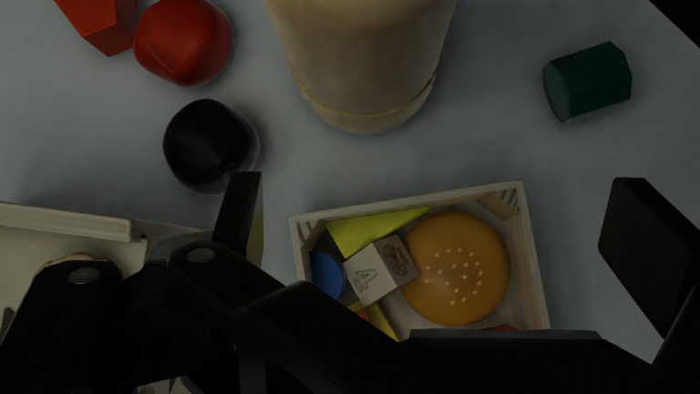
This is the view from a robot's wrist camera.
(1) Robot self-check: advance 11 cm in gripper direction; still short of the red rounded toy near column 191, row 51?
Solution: yep
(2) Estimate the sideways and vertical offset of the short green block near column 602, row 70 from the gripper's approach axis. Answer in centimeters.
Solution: right: 13.7 cm, down: 2.9 cm
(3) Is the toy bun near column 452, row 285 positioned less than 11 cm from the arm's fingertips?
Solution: nope
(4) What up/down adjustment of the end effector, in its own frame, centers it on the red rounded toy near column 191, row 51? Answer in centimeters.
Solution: down: 2.1 cm
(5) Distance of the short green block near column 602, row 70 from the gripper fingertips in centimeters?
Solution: approx. 25.5 cm
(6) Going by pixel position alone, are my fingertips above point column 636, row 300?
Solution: yep
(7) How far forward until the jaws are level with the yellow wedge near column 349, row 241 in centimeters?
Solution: approx. 17.6 cm
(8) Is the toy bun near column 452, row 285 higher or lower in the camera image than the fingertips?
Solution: lower
